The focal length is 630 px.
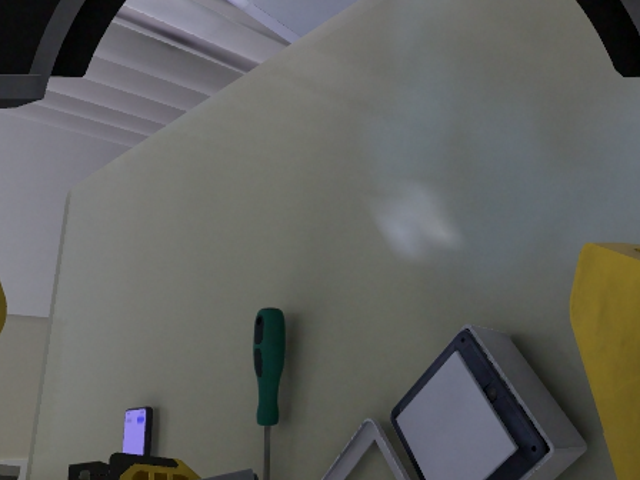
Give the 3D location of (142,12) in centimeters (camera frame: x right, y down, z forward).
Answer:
(-45.8, -58.9, 166.3)

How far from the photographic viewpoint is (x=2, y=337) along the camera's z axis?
5.646 feet

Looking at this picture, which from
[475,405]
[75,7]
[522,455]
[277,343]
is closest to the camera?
[75,7]

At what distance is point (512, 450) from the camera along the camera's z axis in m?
0.308

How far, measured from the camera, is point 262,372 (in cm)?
54.9

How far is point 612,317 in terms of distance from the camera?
0.288 feet

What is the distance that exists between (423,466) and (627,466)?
288 mm

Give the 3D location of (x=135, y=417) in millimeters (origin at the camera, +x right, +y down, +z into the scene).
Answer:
(-229, 221, 794)

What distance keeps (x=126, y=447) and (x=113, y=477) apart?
489 millimetres

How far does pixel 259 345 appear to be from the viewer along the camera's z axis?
55.3 cm

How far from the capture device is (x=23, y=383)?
1.733 meters

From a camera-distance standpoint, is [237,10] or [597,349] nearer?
[597,349]

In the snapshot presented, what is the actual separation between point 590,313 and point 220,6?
1669 mm

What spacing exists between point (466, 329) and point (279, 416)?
249mm

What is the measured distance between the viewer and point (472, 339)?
0.350 meters

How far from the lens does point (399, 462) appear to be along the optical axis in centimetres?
42.2

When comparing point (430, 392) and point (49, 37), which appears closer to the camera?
point (49, 37)
